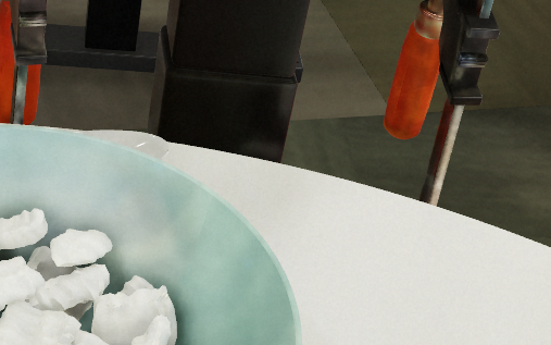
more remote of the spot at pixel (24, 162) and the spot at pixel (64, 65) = the spot at pixel (64, 65)
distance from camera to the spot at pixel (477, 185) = 1.8 metres
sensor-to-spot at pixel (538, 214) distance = 1.8 metres
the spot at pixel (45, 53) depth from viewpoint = 0.6 metres
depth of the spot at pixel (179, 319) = 0.4 metres
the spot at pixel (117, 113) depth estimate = 1.8 metres
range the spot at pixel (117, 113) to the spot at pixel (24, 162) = 1.4 metres
